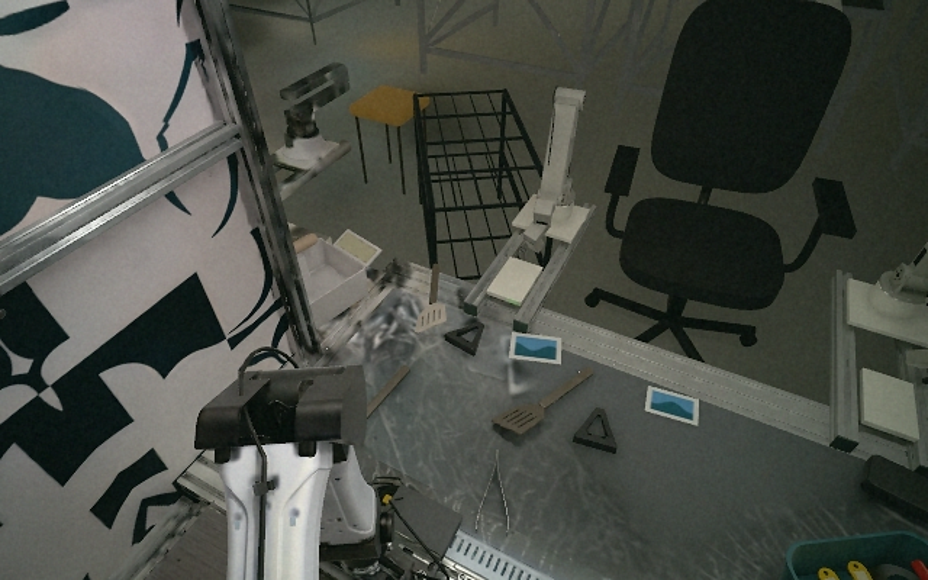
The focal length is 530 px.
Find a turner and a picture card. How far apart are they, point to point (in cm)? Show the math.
Turner: pixel (534, 411), depth ≈ 87.2 cm
Picture card: pixel (548, 354), depth ≈ 97.8 cm
Gap across the image ≈ 9.0 cm
Depth gap = 97.8 - 87.2 = 10.6 cm
Distance = sqrt(gap across the image^2 + depth gap^2) = sqrt(9.0^2 + 10.6^2) = 13.9 cm
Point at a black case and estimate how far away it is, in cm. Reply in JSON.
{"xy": [906, 493], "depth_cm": 75.8}
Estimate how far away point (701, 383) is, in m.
0.937
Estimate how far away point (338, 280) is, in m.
1.125
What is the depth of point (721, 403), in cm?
90.7
